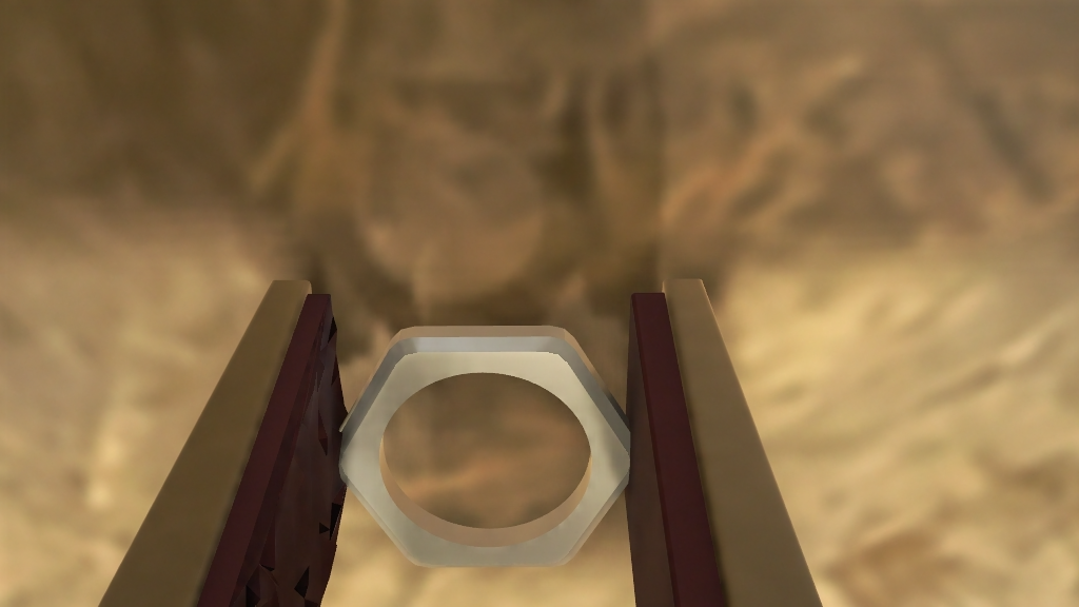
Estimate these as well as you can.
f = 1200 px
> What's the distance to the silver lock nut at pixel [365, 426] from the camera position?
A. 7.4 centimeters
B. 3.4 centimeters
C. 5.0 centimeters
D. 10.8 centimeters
D
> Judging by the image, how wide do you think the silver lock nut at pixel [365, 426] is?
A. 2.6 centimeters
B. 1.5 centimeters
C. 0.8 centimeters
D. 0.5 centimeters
A
